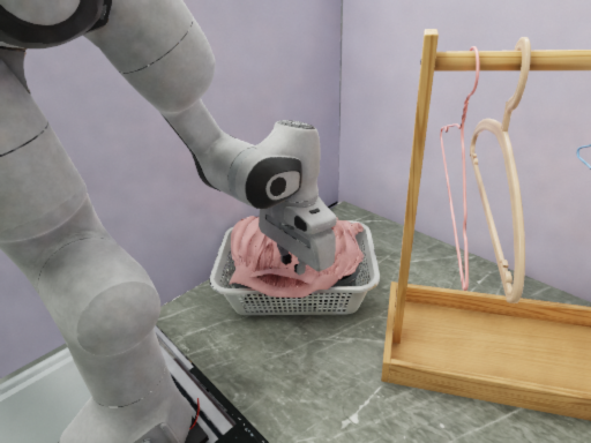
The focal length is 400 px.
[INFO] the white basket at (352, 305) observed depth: 87.5 cm
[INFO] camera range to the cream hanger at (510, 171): 47.1 cm
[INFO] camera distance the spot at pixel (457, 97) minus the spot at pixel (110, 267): 48.9 cm
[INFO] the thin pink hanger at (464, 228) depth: 48.5 cm
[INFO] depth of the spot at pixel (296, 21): 97.9 cm
